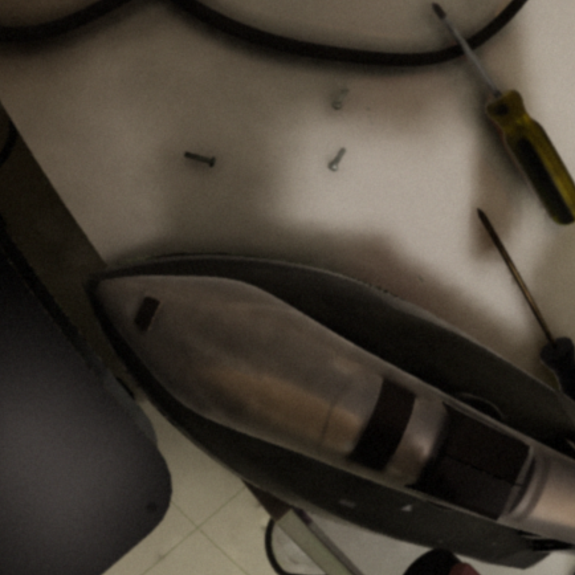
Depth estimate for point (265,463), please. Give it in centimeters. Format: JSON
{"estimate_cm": 20.0}
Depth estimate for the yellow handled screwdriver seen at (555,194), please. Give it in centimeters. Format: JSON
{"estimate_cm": 27.3}
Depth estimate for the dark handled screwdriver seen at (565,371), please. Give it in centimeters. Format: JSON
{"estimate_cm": 28.3}
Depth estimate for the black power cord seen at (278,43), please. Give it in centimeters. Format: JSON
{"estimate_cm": 22.6}
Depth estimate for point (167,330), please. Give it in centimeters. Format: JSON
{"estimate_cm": 17.0}
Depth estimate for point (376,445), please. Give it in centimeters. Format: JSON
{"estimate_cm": 13.5}
